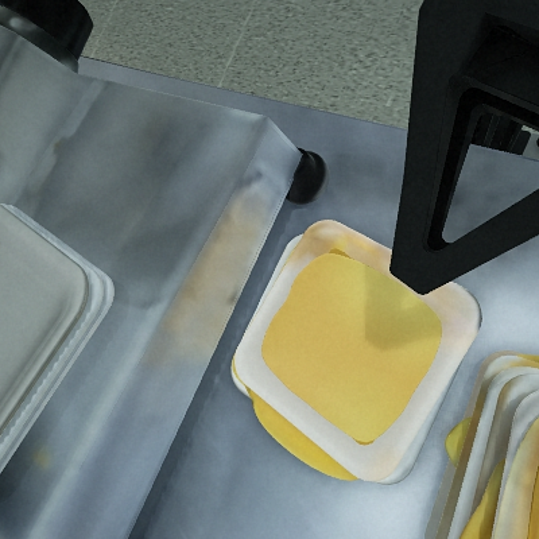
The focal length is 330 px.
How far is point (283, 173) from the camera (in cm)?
23.3
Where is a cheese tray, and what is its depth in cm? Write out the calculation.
Location: (351, 341)
Opposite edges: (266, 296), (437, 399)
Size in pixels = sqrt((437 - 266)^2 + (399 - 296)^2) = 200 px
Physical size: about 12.3 cm
Distance from the camera = focal length * physical size / size in pixels = 330 * 12.3 / 200 = 20.3 cm
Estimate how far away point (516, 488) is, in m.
0.13
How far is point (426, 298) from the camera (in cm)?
20.7
